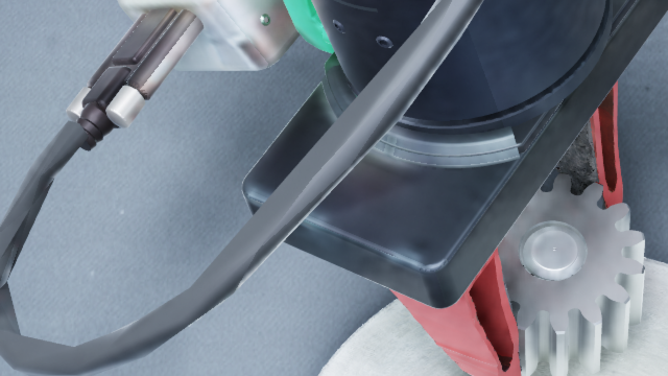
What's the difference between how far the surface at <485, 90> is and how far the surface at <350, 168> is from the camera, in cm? 9.5
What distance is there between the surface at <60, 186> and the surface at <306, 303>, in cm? 7.4
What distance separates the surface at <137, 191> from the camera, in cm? 53.8
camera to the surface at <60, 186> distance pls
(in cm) 54.1
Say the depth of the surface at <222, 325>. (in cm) 51.6
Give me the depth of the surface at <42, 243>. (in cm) 53.2
